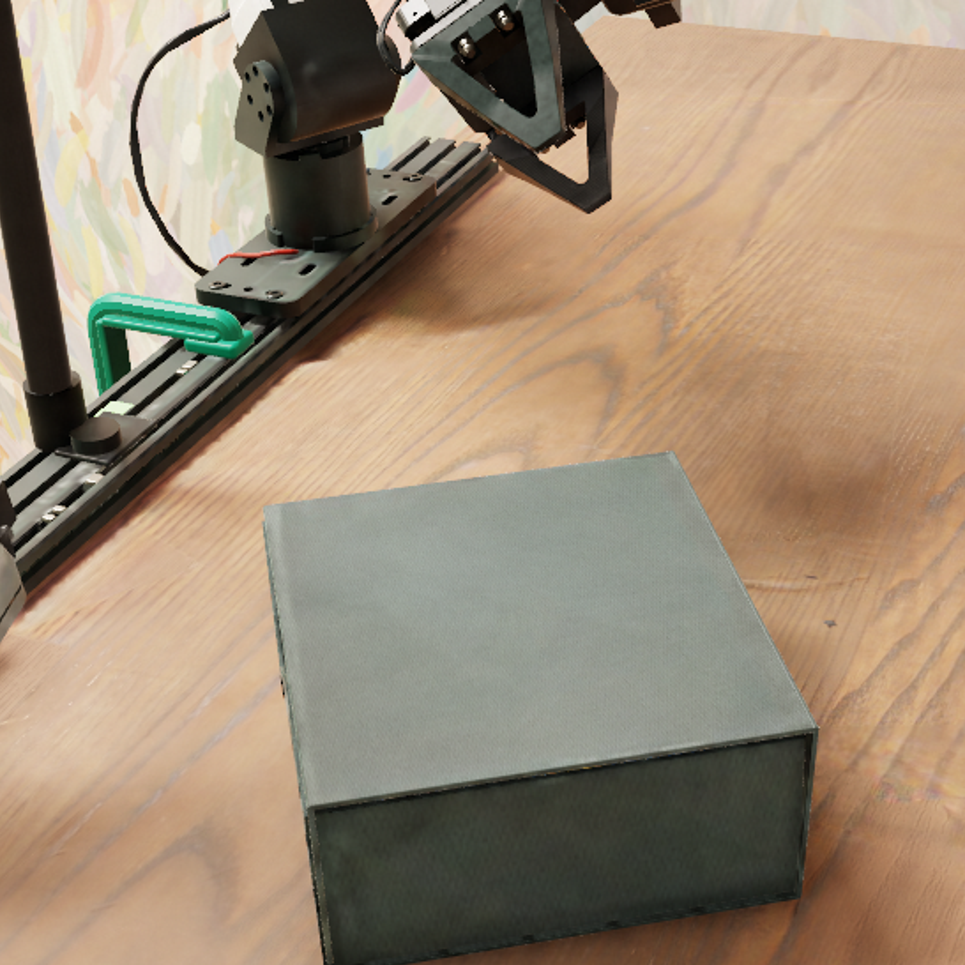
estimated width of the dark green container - 18.4 centimetres.
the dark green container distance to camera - 71.2 centimetres.
